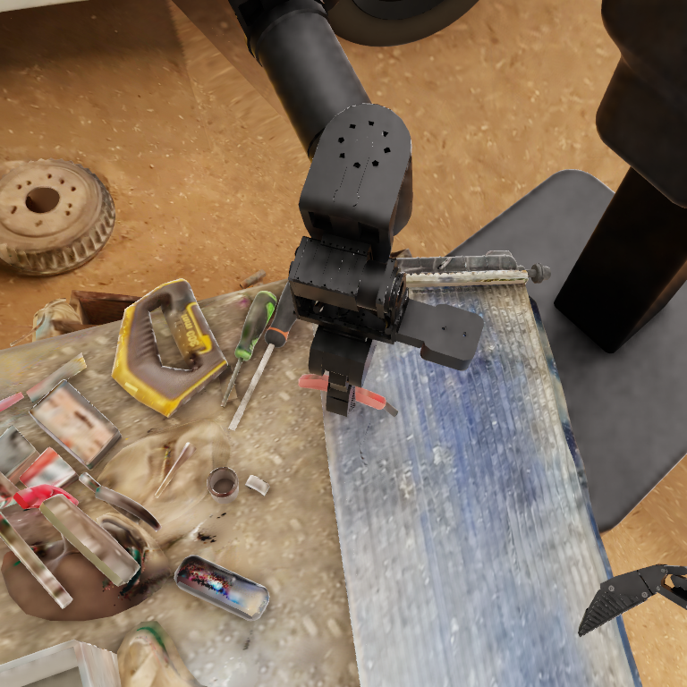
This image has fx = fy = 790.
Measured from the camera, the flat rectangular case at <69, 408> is 940 millimetres away.
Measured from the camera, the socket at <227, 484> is 938 millimetres away.
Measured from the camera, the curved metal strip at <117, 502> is 884 millimetres away.
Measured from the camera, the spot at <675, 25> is 739 millimetres away.
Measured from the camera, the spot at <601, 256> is 1339 millimetres away.
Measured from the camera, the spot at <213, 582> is 858 millimetres away.
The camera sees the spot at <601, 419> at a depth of 1424 millimetres.
